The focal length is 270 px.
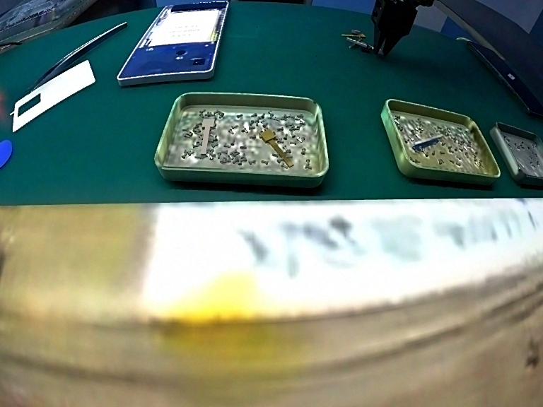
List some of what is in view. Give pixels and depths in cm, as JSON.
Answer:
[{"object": "black rectangular slab", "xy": [521, 91], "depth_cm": 24.5}, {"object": "grey screw tray", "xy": [512, 142], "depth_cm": 18.7}, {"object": "white plastic card", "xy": [54, 92], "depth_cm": 17.9}, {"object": "yellow-green screw tray", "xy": [466, 151], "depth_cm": 16.9}, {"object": "dark metal tweezers", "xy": [44, 78], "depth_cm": 18.1}]

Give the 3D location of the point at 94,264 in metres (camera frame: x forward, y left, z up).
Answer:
(0.077, 0.059, -0.021)

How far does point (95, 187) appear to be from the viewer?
136 millimetres

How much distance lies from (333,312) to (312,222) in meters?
0.03

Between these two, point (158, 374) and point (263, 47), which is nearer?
point (158, 374)

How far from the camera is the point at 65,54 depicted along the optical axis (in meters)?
0.22

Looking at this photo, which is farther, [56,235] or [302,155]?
[302,155]

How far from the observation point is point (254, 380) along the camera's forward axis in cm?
6.5

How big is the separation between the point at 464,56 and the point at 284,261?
1.321 ft

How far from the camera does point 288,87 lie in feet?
0.62

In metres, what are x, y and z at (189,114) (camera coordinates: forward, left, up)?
(0.163, 0.052, 0.056)

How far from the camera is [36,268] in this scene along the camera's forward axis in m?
0.07

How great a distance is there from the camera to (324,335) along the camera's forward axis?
73mm

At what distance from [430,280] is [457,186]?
0.11 meters

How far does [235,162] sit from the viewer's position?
0.478ft

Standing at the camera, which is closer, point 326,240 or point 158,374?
point 158,374

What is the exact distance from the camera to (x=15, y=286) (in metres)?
0.07

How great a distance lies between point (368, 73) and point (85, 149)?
0.23 m
